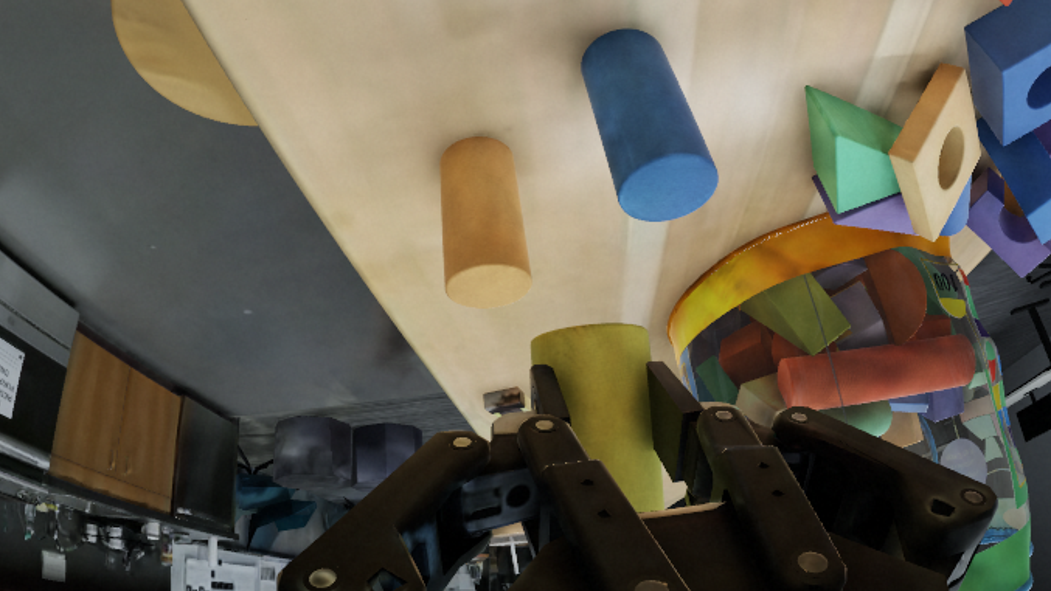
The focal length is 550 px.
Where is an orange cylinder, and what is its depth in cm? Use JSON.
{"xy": [492, 188], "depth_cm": 24.3}
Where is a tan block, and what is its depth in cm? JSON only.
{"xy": [927, 191], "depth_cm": 22.9}
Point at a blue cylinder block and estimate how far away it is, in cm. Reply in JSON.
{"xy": [629, 64], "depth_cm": 19.7}
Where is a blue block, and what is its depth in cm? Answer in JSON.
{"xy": [1017, 76], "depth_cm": 17.7}
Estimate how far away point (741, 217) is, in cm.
34.0
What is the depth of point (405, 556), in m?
0.077
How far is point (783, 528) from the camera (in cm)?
7.3
